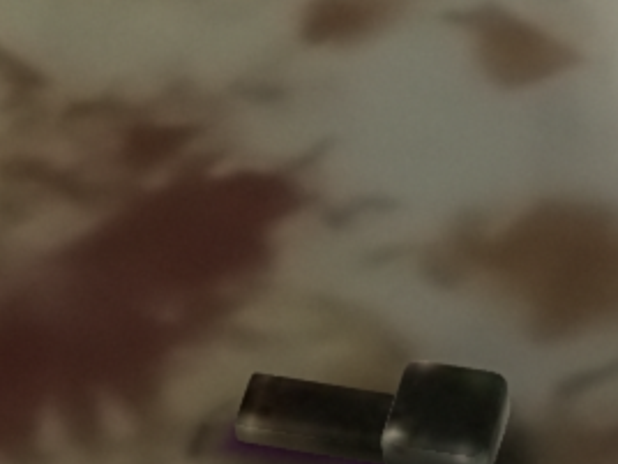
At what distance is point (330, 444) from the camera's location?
0.501 meters

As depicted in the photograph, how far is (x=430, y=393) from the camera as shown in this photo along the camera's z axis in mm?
499

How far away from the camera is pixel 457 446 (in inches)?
19.45

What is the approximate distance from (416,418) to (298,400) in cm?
1.4

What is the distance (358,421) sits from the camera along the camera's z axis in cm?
50.1

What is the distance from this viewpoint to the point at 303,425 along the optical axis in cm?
50.2

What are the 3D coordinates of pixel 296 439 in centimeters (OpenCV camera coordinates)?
(-0.1, 2.1, 50.2)

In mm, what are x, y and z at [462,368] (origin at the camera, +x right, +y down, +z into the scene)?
(16, 14, 501)

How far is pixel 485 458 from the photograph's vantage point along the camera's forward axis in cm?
49.5

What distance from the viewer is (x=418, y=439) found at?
49.5 centimetres

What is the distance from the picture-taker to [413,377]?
0.500 metres

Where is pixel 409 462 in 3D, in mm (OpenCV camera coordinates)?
(10, 23, 497)

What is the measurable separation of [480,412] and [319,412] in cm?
1.7

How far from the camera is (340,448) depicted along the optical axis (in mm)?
501
